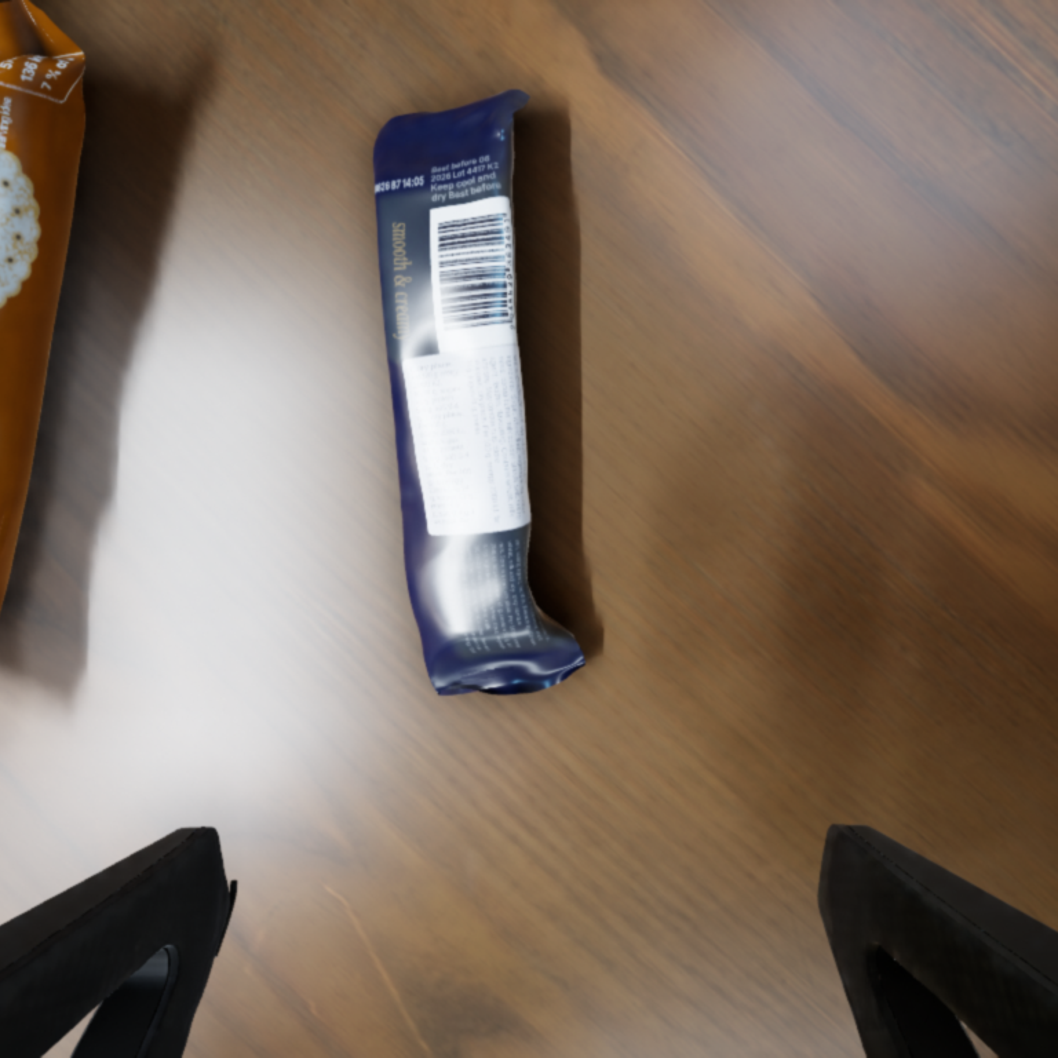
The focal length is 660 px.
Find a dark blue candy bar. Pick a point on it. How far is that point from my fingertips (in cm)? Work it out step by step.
Where the fingertips would meet: pixel (525, 857), depth: about 8.9 cm
Dark blue candy bar: pixel (478, 506), depth: about 15.2 cm
Ahead = object depth - fingertip depth = 15.2 - 8.9 = 6.3 cm
Right of the fingertips: about -1.0 cm
Down from the fingertips: about -5.0 cm
Straight-line distance = sqrt(ahead^2 + right^2 + down^2) = sqrt(6.3^2 + (-1.0)^2 + (-5.0)^2) = 8.1 cm
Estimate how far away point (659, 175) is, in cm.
15.8
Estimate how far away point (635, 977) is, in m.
0.19
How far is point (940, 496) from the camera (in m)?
0.16
